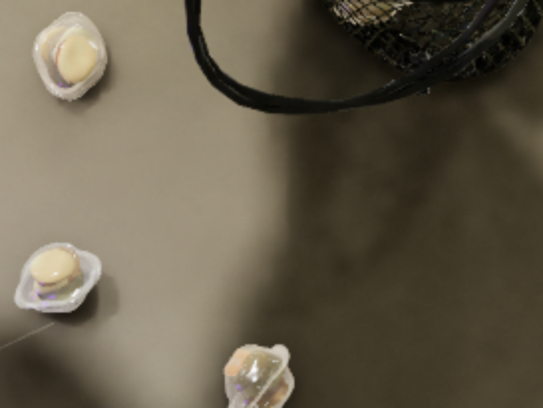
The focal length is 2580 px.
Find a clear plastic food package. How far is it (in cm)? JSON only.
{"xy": [64, 54], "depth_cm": 137.3}
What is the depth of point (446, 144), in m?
1.375
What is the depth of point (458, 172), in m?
1.366
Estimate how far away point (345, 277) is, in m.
1.337
